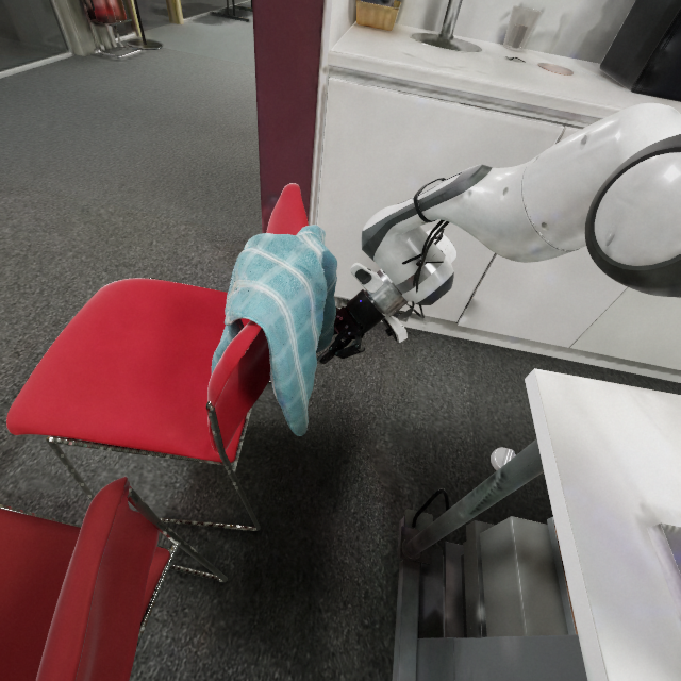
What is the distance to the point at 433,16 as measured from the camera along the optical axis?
1.18 metres

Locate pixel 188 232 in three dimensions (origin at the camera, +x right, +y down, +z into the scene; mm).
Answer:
(-765, -545, 1786)

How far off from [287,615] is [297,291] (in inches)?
32.50

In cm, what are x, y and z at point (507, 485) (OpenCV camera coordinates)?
(23.5, 20.5, 49.9)

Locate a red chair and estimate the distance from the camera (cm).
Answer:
(172,403), 70.8 cm

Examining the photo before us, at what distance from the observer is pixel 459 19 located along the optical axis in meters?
1.18

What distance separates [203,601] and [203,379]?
55.5 centimetres

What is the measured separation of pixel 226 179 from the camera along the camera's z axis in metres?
2.18

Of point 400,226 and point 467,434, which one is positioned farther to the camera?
point 467,434

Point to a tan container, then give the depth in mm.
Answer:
[369, 12], 1054 mm

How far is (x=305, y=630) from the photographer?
0.84 meters

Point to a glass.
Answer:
(518, 34)

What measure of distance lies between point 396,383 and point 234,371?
0.88 meters

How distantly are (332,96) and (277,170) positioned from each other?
0.25 m

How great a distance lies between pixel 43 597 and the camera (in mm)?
494

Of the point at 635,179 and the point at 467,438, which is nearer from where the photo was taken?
the point at 635,179

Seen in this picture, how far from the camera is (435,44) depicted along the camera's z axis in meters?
1.17

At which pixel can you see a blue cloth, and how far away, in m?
[264, 276], 0.474 m

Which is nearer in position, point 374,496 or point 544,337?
point 374,496

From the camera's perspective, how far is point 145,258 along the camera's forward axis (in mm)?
1621

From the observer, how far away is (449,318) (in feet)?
4.60
